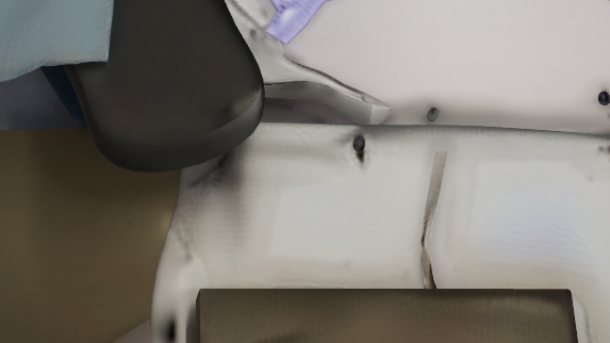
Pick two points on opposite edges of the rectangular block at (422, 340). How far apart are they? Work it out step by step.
Actual span ~ 27.0 cm
Edges: (196, 340), (577, 340)
Apparent span = 577 - 196 = 381 px
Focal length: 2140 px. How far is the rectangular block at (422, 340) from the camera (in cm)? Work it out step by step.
Depth = focal length * actual span / apparent span = 2140 * 27.0 / 381 = 151.7 cm
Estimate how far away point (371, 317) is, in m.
1.525
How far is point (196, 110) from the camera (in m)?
1.527
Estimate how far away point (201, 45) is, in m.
1.567
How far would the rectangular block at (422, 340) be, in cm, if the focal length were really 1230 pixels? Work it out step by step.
Depth = focal length * actual span / apparent span = 1230 * 27.0 / 381 = 87.2 cm
